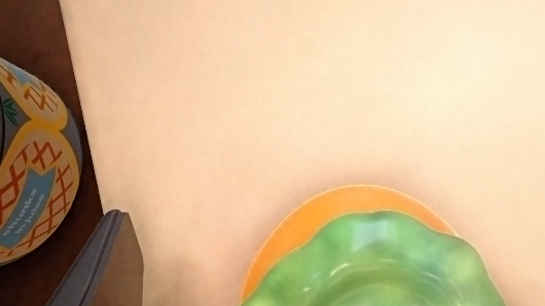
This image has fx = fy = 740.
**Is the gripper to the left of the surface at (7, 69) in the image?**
No

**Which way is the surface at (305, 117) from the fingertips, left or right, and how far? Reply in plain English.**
That's 1.1 cm to the left.

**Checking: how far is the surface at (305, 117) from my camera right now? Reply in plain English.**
Close to 12.6 cm.

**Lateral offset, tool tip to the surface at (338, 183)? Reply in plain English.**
From here, 0.5 cm to the left.

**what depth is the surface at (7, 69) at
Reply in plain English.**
It's 19.2 cm away.

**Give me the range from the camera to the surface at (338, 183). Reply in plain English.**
Estimated at 12.4 cm.

